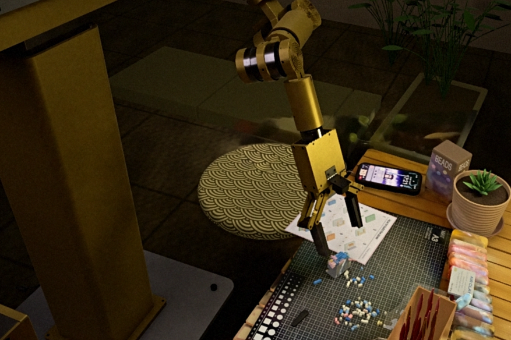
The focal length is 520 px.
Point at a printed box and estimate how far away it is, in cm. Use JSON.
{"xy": [441, 168], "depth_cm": 123.4}
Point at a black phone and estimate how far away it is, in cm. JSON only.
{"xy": [375, 176], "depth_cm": 131.6}
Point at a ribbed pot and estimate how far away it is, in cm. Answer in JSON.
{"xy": [486, 188], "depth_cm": 113.6}
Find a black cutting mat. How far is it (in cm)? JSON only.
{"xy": [411, 251], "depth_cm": 112.5}
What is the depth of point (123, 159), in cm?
101.6
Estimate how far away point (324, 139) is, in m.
0.944
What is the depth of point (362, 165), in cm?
135.3
